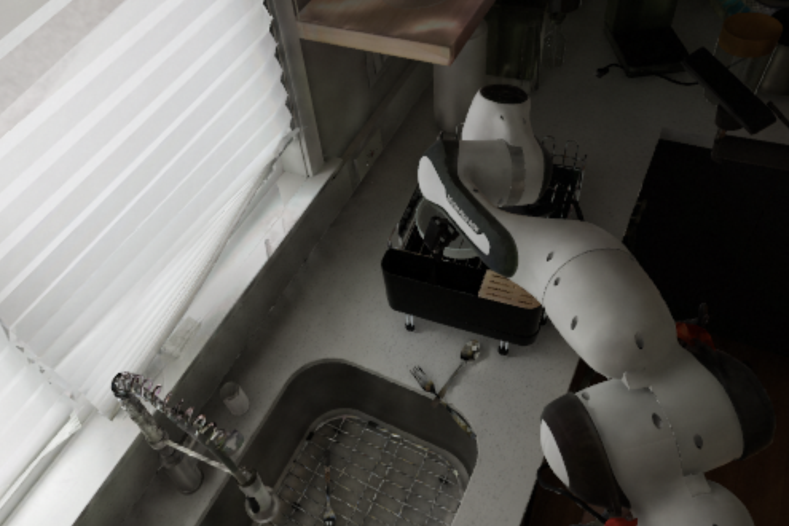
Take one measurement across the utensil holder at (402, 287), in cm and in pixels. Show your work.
True size ~ 29.1 cm
Edges: (382, 271), (541, 313)
Size in pixels = sqrt((541 - 382)**2 + (313 - 271)**2) = 164 px
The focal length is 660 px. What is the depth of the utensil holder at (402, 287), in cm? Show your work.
Distance = focal length * true size / size in pixels = 660 * 29.1 / 164 = 117.1 cm
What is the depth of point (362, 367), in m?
1.347
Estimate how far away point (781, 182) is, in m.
1.633
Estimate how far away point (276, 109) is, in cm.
129.1
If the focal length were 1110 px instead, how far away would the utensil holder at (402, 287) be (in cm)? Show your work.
Distance = focal length * true size / size in pixels = 1110 * 29.1 / 164 = 197.0 cm
